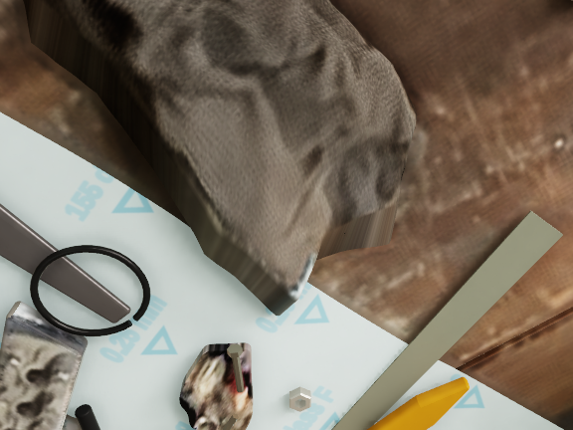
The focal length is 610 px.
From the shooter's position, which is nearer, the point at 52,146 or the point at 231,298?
the point at 52,146

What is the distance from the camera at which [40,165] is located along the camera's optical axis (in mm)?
282

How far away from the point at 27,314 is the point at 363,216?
0.563ft

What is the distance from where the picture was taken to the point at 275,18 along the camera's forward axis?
23.5 centimetres

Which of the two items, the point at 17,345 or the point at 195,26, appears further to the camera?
the point at 17,345

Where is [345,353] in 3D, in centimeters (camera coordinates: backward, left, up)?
(-33.5, -3.3, -7.7)

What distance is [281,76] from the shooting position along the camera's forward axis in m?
0.236

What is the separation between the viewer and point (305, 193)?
27.0 cm

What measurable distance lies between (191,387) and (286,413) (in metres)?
0.059

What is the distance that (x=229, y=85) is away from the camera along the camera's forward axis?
0.237 m

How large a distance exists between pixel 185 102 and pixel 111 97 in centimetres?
4.0

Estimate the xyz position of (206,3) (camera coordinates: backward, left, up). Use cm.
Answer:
(-22.7, 2.9, 7.8)

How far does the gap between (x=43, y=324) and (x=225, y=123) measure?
0.147 m

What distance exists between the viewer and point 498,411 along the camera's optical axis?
1.170 ft

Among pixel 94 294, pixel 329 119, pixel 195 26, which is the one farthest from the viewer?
pixel 94 294

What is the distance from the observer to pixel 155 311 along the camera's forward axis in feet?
1.046

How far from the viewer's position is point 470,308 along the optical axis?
32.1 cm
